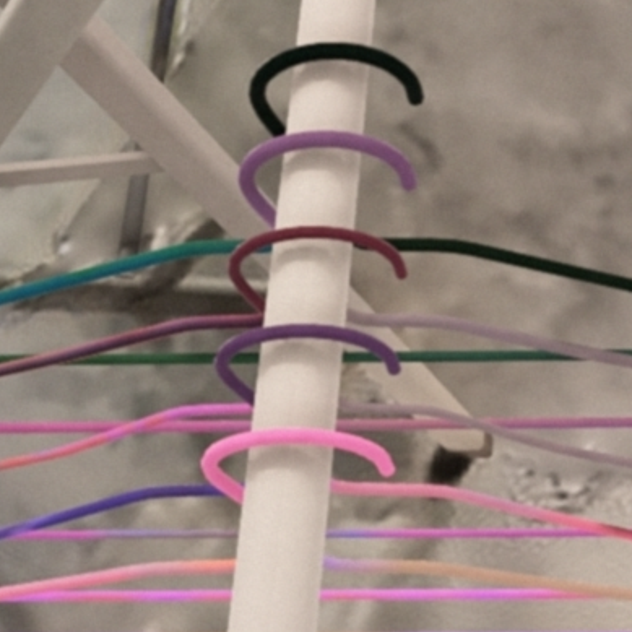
Who's farther from the camera here, the wire hanger at pixel 519,507 or the spot at 127,597?
[a] the spot at 127,597 [b] the wire hanger at pixel 519,507
[a]
Determine whether the spot at 527,260 is positioned farther from the camera than the spot at 8,65.
[a] Yes [b] No
[b]
Quick one: the spot at 320,264 or the spot at 223,203, which is farther out from the camera?
[a] the spot at 320,264 [b] the spot at 223,203
[b]
How far is it from the wire hanger at pixel 519,507 over to the spot at 320,264?
[a] 4.9 cm [b] 14.7 cm [c] 8.5 cm [d] 2.8 cm
[b]
Note to self: check how much farther the spot at 127,216 is from the camera than the spot at 259,533.
[a] 152.2 cm [b] 311.5 cm [c] 74.3 cm
[a]
Estimate how far the spot at 127,597 lies from the spot at 223,203 in the physical scene.
[a] 72.8 cm [b] 41.1 cm
[a]
how far apart the spot at 127,216 and the spot at 8,65
[a] 85.7 cm [b] 19.8 cm [c] 9.5 cm [d] 41.2 cm
[a]
How far are the spot at 259,533 and the spot at 527,260 from each other?
[a] 19.4 cm [b] 29.5 cm
[a]
